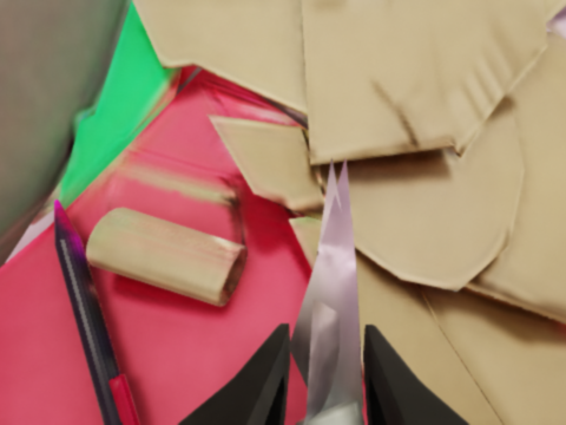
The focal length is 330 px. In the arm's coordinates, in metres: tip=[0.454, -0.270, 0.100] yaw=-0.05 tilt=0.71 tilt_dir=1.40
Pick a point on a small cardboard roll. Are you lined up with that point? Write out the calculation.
Small cardboard roll: at (129, 249)
Going straight down, the gripper lands at: (312, 328)
Offset right in the image ≈ -0.092 m
Offset up in the image ≈ 0.037 m
Image right, in the arm's axes = (cos(yaw), sin(yaw)) = (cos(-0.05), sin(-0.05)) = (0.999, -0.050)
Image up, in the arm's axes = (-sin(yaw), cos(yaw)) = (0.050, 0.999)
Move = offset right · image right + offset up · image up = -0.092 · (0.999, -0.050) + 0.037 · (0.050, 0.999) = (-0.090, 0.042) m
New position = tip + move = (0.454, -0.270) + (-0.090, 0.042) = (0.364, -0.228) m
Distance to move = √((-0.090)² + 0.042²) = 0.099 m
Lined up (within 0.02 m)? 0.099 ≥ 0.02, so no
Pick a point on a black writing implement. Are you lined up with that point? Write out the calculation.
Black writing implement: at (72, 255)
Going straight down, the gripper lands at: (312, 328)
Offset right in the image ≈ -0.124 m
Offset up in the image ≈ 0.035 m
Image right, in the arm's axes = (cos(yaw), sin(yaw)) = (cos(-0.05), sin(-0.05)) = (0.999, -0.050)
Image up, in the arm's axes = (-sin(yaw), cos(yaw)) = (0.050, 0.999)
Move = offset right · image right + offset up · image up = -0.124 · (0.999, -0.050) + 0.035 · (0.050, 0.999) = (-0.122, 0.041) m
New position = tip + move = (0.454, -0.270) + (-0.122, 0.041) = (0.332, -0.229) m
Distance to move = √((-0.122)² + 0.041²) = 0.129 m
Lined up (within 0.02 m)? 0.129 ≥ 0.02, so no
